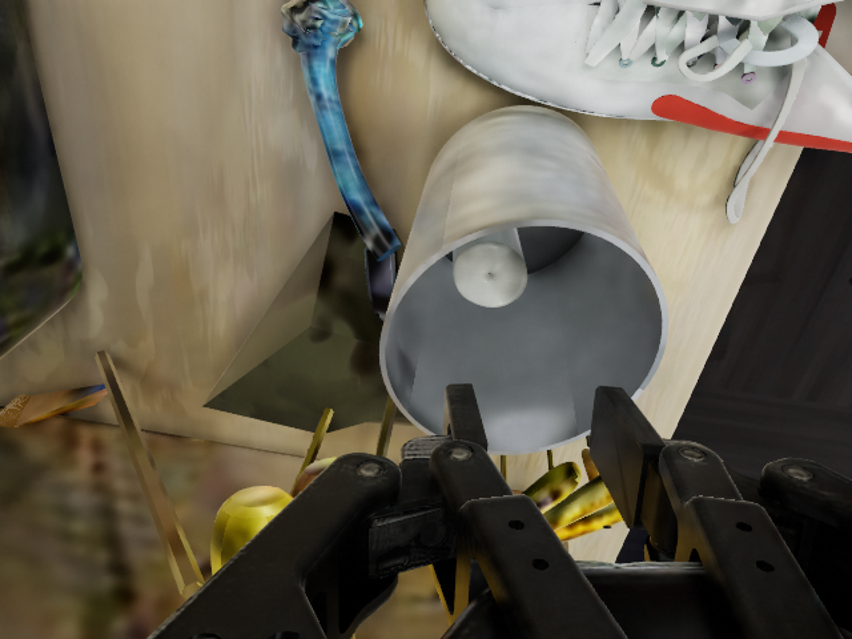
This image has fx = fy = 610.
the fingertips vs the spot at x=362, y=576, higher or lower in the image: higher
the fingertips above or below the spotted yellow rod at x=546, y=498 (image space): above
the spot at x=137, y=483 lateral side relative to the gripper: left
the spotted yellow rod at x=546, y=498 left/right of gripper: right
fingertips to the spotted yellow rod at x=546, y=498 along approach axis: 8 cm
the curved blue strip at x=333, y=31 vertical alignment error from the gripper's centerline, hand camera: 12 cm up
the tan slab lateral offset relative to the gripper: 29 cm left
